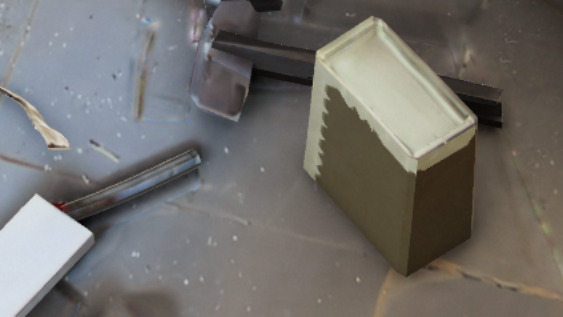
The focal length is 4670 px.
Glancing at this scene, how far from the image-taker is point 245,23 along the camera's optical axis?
12.093ft

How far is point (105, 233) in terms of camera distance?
362.3cm

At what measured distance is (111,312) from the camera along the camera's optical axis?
3587mm

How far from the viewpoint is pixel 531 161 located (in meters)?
3.672

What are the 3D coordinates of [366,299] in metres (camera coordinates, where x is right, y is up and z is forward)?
(0.066, -0.108, 3.602)

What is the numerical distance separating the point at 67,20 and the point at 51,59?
3.8cm

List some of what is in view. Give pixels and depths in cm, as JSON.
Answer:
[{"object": "pale green box", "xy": [414, 127], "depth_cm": 350.0}, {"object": "white square tube", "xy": [28, 261], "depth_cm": 355.3}]

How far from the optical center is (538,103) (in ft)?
12.139

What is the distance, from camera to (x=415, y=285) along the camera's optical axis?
361.0 centimetres

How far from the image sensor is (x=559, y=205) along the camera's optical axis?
3.653 metres

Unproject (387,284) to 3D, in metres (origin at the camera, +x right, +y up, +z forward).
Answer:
(0.082, -0.097, 3.610)

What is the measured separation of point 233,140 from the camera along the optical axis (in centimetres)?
367.1
